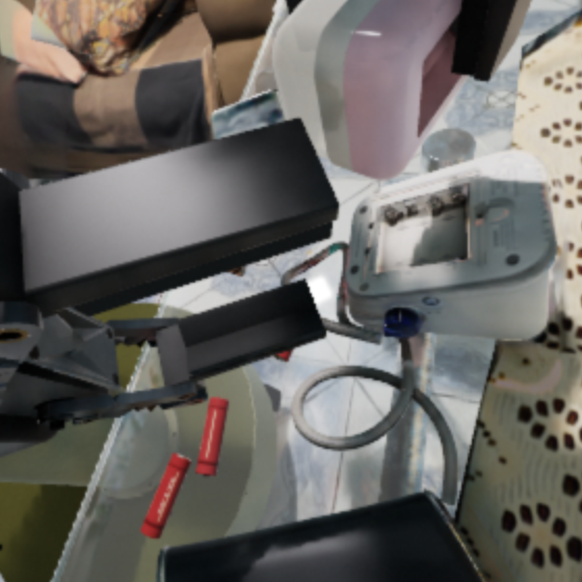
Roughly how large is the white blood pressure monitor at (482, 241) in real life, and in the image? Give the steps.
Real size ~ 12.0 cm
Edge pixels: (351, 229), (556, 249)
Size in pixels = sqrt((556 - 351)**2 + (249 - 229)**2) = 206 px
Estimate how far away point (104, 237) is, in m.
0.071
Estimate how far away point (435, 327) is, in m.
0.256
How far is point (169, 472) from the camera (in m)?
0.263
